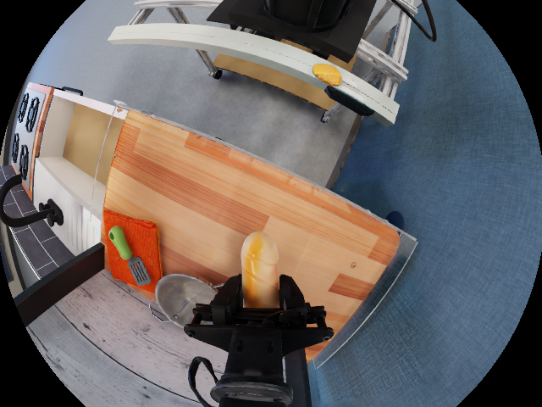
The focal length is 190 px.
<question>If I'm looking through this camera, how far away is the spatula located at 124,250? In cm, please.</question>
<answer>About 18.4 centimeters.</answer>
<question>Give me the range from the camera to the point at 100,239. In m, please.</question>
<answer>Around 0.205 meters.</answer>
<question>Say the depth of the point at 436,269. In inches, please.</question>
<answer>Estimated at 6.8 inches.</answer>
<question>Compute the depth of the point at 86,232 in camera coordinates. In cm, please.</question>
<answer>It's roughly 20.3 centimeters from the lens.</answer>
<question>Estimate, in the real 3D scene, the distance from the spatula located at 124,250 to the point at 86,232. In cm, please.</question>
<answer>Around 11.8 centimeters, point to point.</answer>
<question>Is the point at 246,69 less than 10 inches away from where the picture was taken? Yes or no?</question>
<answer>No.</answer>
